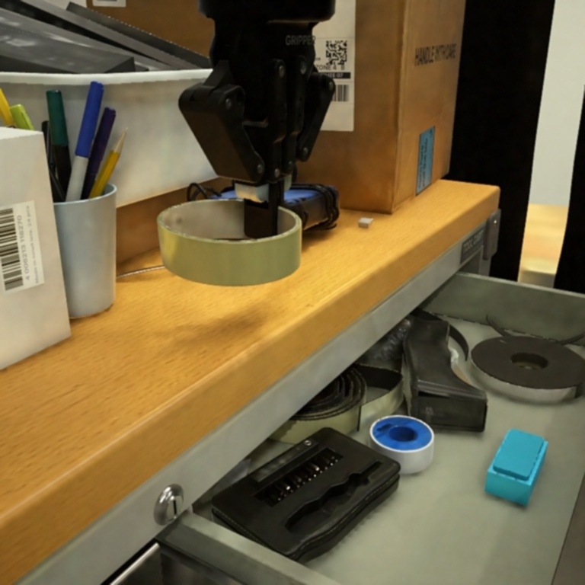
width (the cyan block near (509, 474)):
3.8 cm
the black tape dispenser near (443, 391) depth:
55.1 cm
